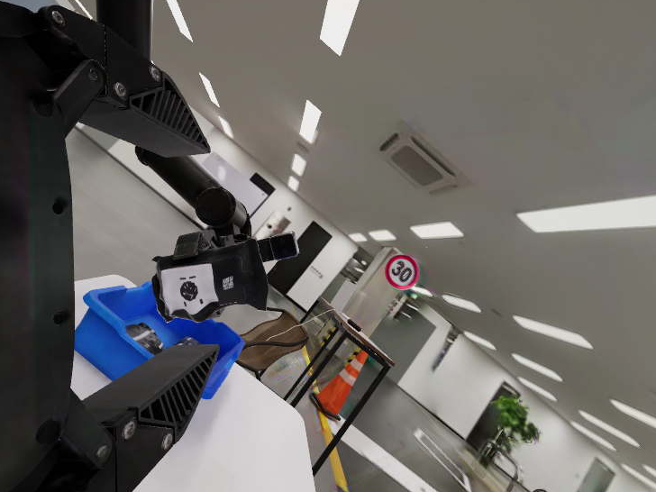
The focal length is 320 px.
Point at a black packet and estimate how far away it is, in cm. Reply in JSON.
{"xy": [229, 265], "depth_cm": 36.1}
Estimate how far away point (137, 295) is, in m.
0.60
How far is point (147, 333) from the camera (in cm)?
55.3
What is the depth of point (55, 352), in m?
0.07
